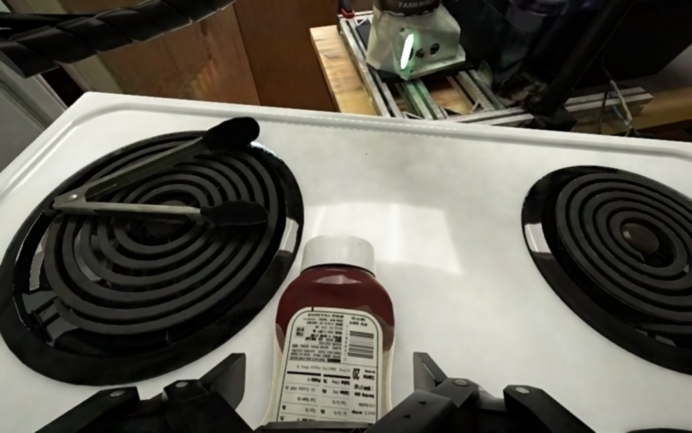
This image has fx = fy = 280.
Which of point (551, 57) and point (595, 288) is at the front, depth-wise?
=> Point (595, 288).
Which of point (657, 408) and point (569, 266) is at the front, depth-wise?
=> Point (657, 408).
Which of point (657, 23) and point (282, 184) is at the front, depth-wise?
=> Point (282, 184).
